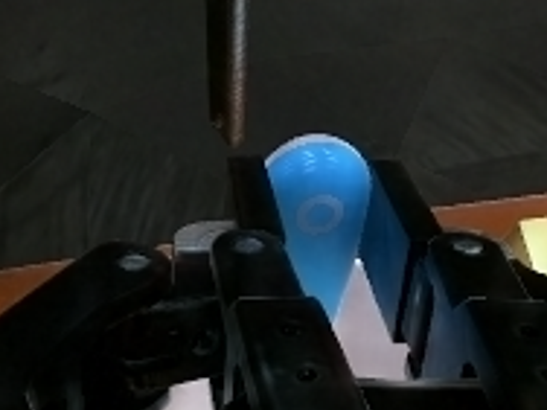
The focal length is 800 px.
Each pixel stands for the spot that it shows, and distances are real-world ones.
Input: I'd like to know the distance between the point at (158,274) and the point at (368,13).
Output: 38.8in
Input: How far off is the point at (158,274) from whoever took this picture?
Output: 4.6in
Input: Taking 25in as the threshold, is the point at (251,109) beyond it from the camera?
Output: Yes
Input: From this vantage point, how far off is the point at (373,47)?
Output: 40.7in
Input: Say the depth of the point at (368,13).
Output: 41.7in
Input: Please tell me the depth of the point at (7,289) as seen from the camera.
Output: 15.9in
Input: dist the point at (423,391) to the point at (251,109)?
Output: 34.6in
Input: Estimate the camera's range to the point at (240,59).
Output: 10.3in
